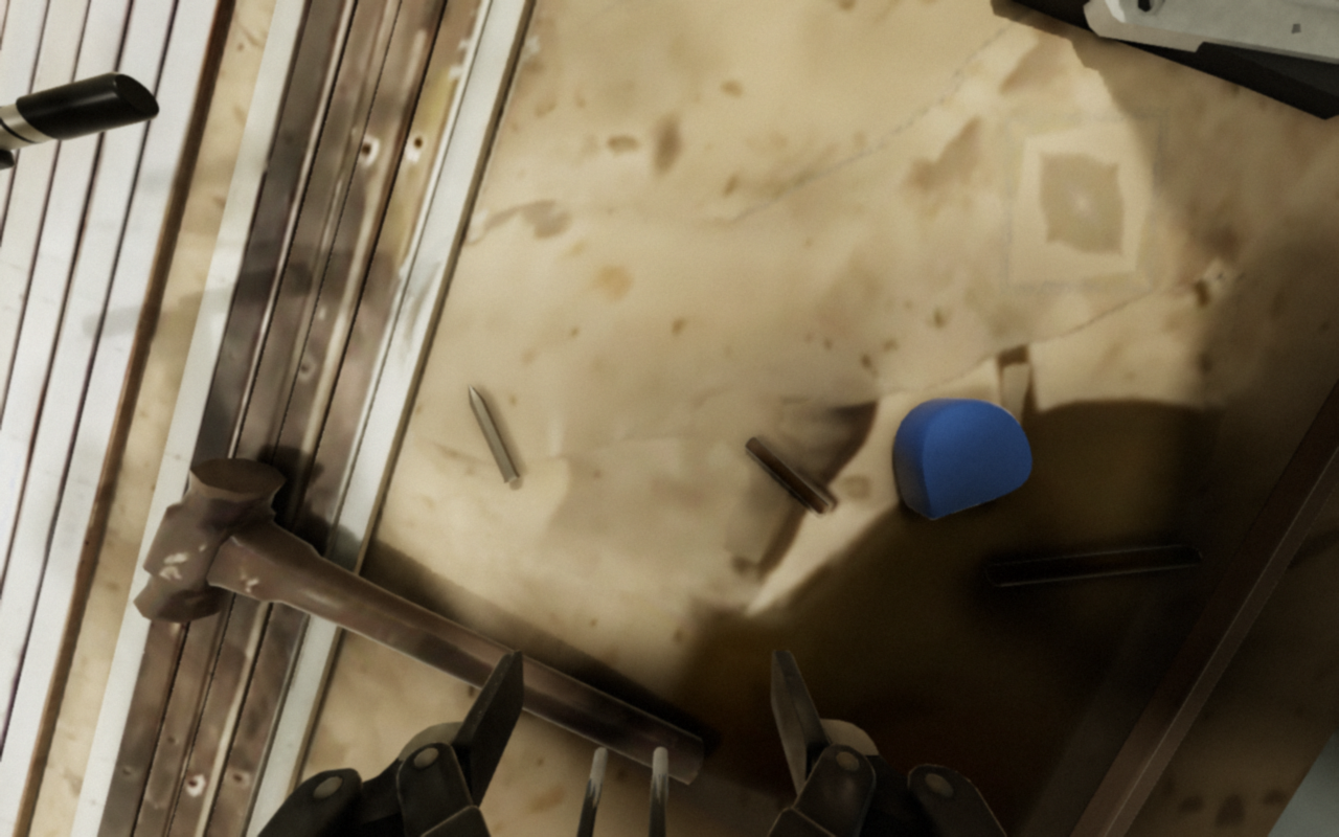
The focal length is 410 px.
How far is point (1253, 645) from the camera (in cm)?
26.4
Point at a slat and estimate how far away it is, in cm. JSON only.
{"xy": [75, 194], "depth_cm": 24.2}
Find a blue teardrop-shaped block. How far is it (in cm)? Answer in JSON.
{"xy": [955, 469], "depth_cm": 22.3}
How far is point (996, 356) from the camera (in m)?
0.25
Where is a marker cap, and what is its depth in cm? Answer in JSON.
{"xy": [129, 103], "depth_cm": 16.0}
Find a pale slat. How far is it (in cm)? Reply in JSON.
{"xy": [233, 215], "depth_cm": 24.2}
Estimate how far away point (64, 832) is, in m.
0.29
